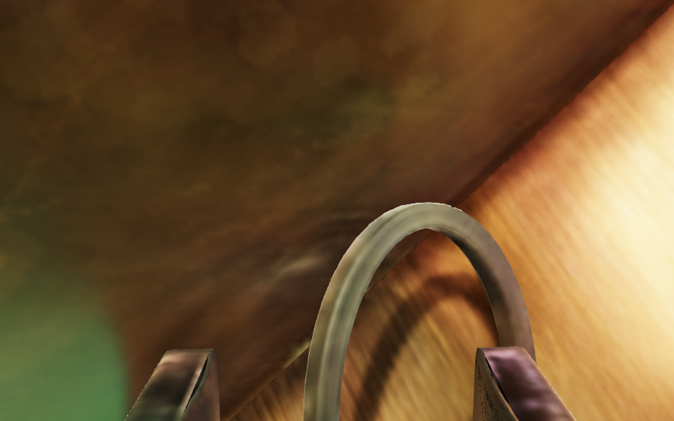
* **measured depth of the point at 539,110 (inches):** 5
* **the point at 516,237 camera depth (inches):** 5
* **the point at 399,175 camera range (inches):** 5
* **distance from the point at 48,368 to the point at 650,349 (inches):** 4
* **estimated depth of the point at 48,368 (inches):** 5
* **the point at 668,419 distance from lens (inches):** 4
* **the point at 650,349 depth from viewpoint (inches):** 4
